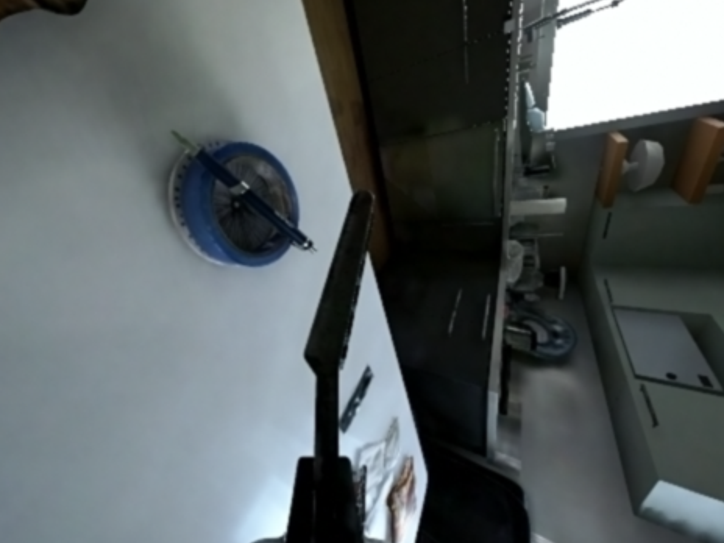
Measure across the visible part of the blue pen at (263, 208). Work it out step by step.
True size: about 14.0 cm
Edges: (172, 129), (313, 252)
Size in pixels = sqrt((313 - 172)^2 + (252 - 129)^2) = 187 px
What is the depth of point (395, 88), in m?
1.64
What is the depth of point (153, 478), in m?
0.18
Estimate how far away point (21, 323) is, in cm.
13.0
